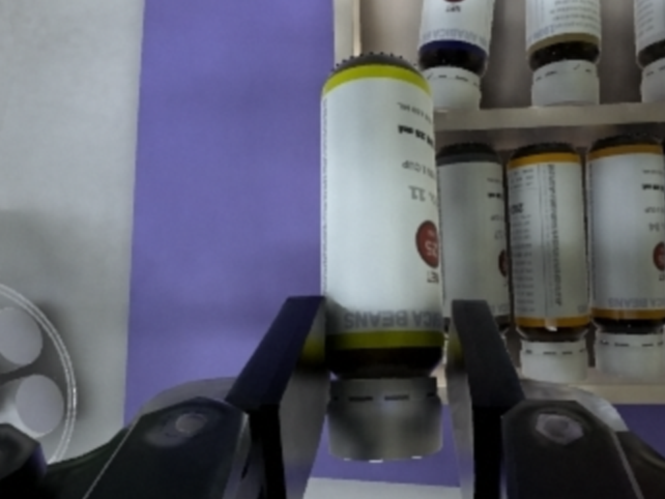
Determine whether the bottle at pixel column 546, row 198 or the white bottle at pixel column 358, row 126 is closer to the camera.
the white bottle
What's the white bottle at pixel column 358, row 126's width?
2.3 centimetres
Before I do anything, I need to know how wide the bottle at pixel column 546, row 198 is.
2.4 centimetres
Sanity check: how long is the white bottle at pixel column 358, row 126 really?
6.3 centimetres
